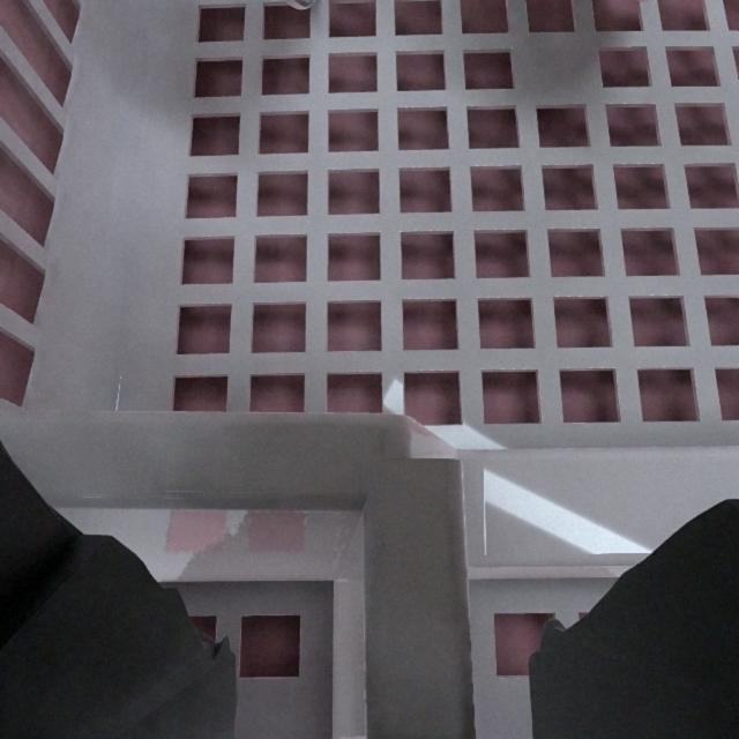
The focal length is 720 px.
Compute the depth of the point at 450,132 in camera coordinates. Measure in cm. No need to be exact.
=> 20 centimetres
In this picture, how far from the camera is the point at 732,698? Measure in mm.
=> 52 millimetres
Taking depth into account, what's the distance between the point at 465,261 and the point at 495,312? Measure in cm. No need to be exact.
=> 2 centimetres
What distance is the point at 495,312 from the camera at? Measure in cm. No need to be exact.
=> 21 centimetres
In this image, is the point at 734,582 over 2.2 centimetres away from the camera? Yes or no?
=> yes
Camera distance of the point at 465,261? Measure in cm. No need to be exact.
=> 19 centimetres
